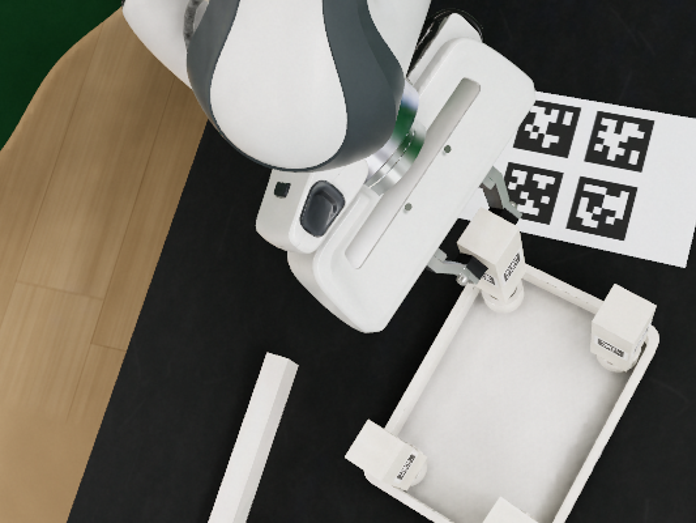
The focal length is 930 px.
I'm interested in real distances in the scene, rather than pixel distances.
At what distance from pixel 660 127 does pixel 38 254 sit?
1.291 m

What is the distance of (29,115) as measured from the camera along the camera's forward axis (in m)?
1.846

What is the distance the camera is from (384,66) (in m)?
0.401

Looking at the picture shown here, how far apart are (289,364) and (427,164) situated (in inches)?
9.82

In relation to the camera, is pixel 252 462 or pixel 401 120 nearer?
pixel 401 120

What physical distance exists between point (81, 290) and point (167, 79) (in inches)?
17.34

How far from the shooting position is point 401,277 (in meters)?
0.592

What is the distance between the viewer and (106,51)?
1.848 m

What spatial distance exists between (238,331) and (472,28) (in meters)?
0.346

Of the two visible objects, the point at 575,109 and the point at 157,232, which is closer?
the point at 575,109

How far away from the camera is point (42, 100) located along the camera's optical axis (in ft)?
6.070

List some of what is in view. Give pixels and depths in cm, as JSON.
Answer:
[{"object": "white desk leg", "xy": [633, 319], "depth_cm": 60.7}]

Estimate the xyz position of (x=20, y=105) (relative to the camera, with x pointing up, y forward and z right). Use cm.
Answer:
(30.8, 182.1, -64.6)

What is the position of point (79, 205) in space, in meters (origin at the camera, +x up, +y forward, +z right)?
(0.105, 1.758, -0.511)

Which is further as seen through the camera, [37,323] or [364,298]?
[37,323]

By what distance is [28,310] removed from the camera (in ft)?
5.636

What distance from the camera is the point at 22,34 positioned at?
5.737 ft

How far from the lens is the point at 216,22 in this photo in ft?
1.292
